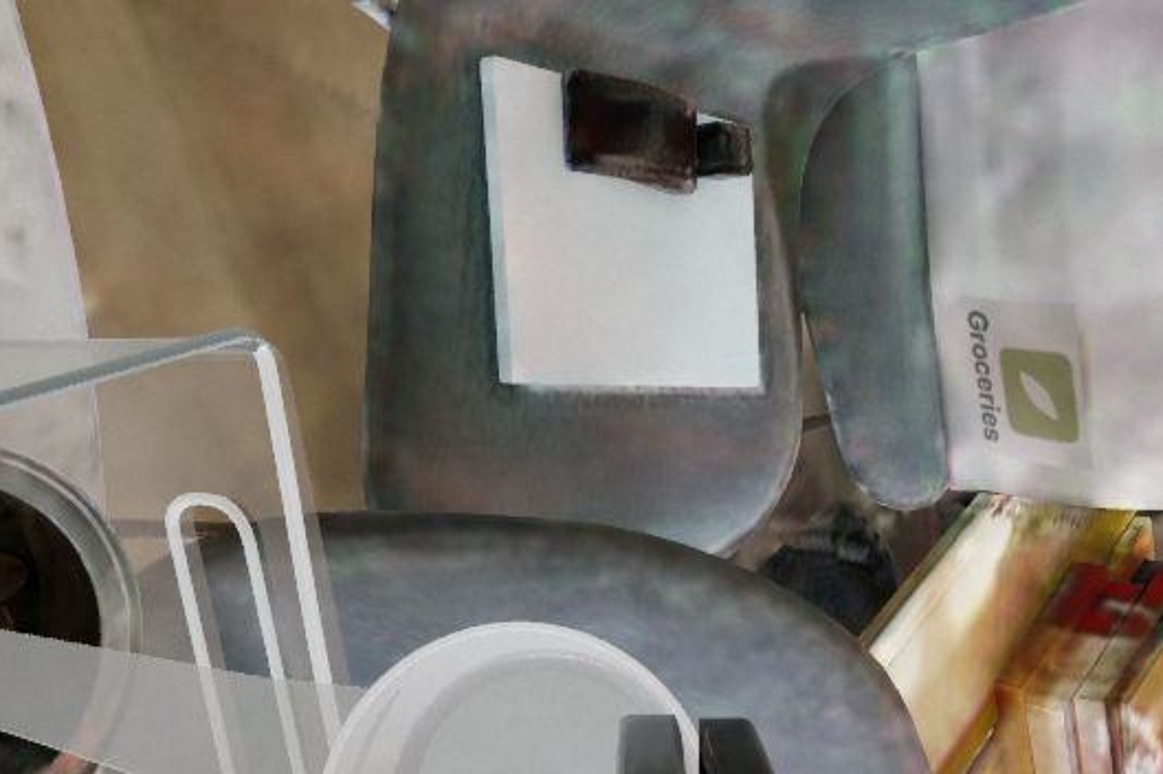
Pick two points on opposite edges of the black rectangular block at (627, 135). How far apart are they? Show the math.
Actual size ≈ 6.5 cm
Opposite edges: (618, 177), (641, 81)
Size in pixels = √((641 − 618)² + (177 − 81)²) = 99 px
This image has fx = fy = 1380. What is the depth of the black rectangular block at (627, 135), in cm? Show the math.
Distance = focal length × actual size ÷ size in pixels = 1380 × 6.5 ÷ 99 = 90.6 cm
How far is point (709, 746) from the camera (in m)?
0.15
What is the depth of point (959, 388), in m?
1.32
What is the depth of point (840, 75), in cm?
108.3
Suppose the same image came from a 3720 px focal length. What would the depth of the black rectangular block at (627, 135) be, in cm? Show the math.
Distance = focal length × actual size ÷ size in pixels = 3720 × 6.5 ÷ 99 = 244.2 cm
